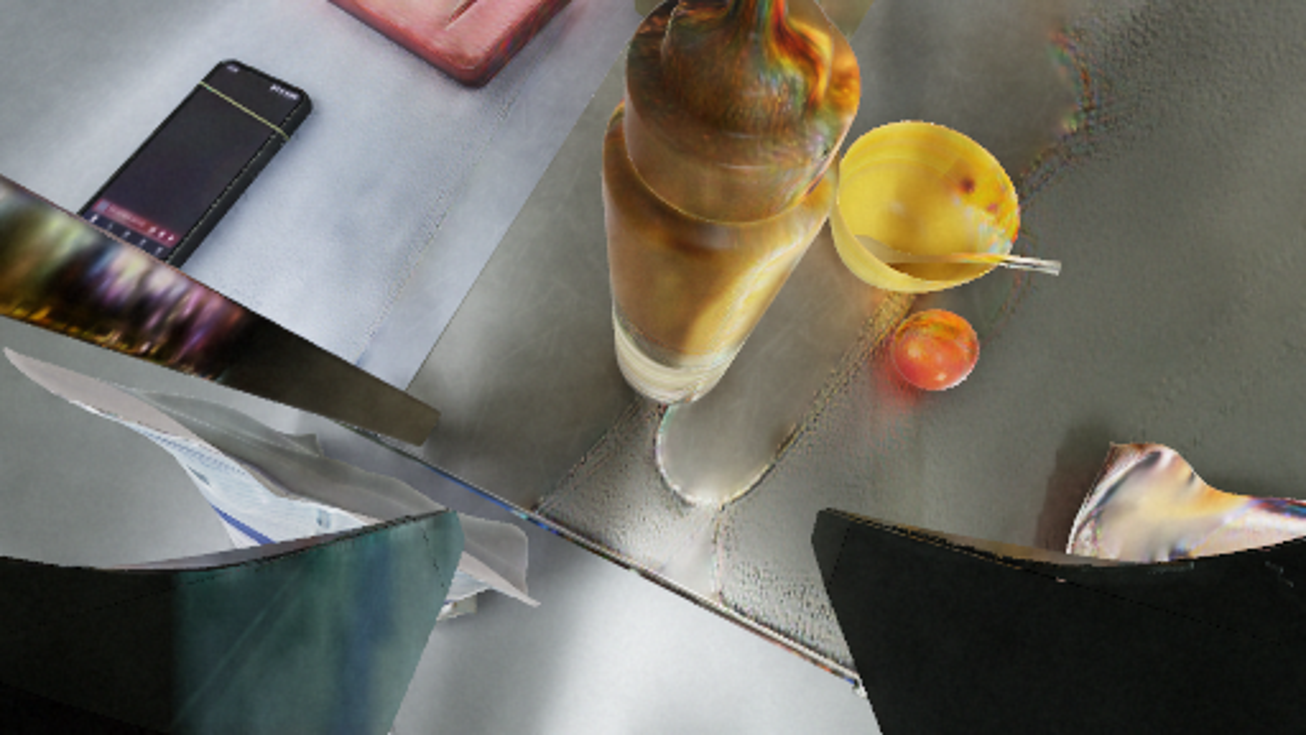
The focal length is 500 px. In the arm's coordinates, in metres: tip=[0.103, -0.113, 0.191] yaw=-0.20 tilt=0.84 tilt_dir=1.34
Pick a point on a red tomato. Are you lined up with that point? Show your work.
Red tomato: pixel (932, 363)
Where the gripper would land if lowered vertically: (632, 509)
Gap right in the image ≈ 0.177 m
Gap up in the image ≈ 0.085 m
Image right, in the arm's axes = (cos(yaw), sin(yaw)) = (cos(-0.20), sin(-0.20)) = (0.980, -0.199)
Image up, in the arm's axes = (-sin(yaw), cos(yaw)) = (0.199, 0.980)
Move = gap right × image right + gap up × image up = 0.177 × (0.980, -0.199) + 0.085 × (0.199, 0.980) = (0.190, 0.048) m
New position = tip + move = (0.103, -0.113) + (0.190, 0.048) = (0.293, -0.065) m
Length of the move = √(0.190² + 0.048²) = 0.196 m
Lined up (within 0.02 m)? 0.196 ≥ 0.02, so no
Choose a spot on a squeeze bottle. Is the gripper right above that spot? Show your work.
Squeeze bottle: pixel (684, 297)
Where the gripper would land if lowered vertically: (632, 509)
Gap right in the image ≈ 0.016 m
Gap up in the image ≈ 0.064 m
Image right, in the arm's axes = (cos(yaw), sin(yaw)) = (cos(-0.20), sin(-0.20)) = (0.980, -0.199)
Image up, in the arm's axes = (-sin(yaw), cos(yaw)) = (0.199, 0.980)
Move = gap right × image right + gap up × image up = 0.016 × (0.980, -0.199) + 0.064 × (0.199, 0.980) = (0.028, 0.060) m
New position = tip + move = (0.103, -0.113) + (0.028, 0.060) = (0.131, -0.053) m
Length of the move = √(0.028² + 0.060²) = 0.066 m
Lined up (within 0.02 m)? 0.066 ≥ 0.02, so no
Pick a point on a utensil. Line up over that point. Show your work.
Utensil: pixel (1049, 266)
Where the gripper would land if lowered vertically: (632, 509)
Gap right in the image ≈ 0.229 m
Gap up in the image ≈ 0.130 m
Image right, in the arm's axes = (cos(yaw), sin(yaw)) = (cos(-0.20), sin(-0.20)) = (0.980, -0.199)
Image up, in the arm's axes = (-sin(yaw), cos(yaw)) = (0.199, 0.980)
Move = gap right × image right + gap up × image up = 0.229 × (0.980, -0.199) + 0.130 × (0.199, 0.980) = (0.250, 0.082) m
New position = tip + move = (0.103, -0.113) + (0.250, 0.082) = (0.353, -0.031) m
Length of the move = √(0.250² + 0.082²) = 0.263 m
Already lined up (within 0.02 m)? 0.263 ≥ 0.02, so no
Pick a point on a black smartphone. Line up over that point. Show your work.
Black smartphone: pixel (159, 200)
Where the gripper would land if lowered vertically: (632, 509)
Gap right in the image ≈ -0.333 m
Gap up in the image ≈ 0.207 m
Image right, in the arm's axes = (cos(yaw), sin(yaw)) = (cos(-0.20), sin(-0.20)) = (0.980, -0.199)
Image up, in the arm's axes = (-sin(yaw), cos(yaw)) = (0.199, 0.980)
Move = gap right × image right + gap up × image up = -0.333 × (0.980, -0.199) + 0.207 × (0.199, 0.980) = (-0.285, 0.269) m
New position = tip + move = (0.103, -0.113) + (-0.285, 0.269) = (-0.182, 0.156) m
Length of the move = √((-0.285)² + 0.269²) = 0.392 m
Already lined up (within 0.02 m)? 0.392 ≥ 0.02, so no
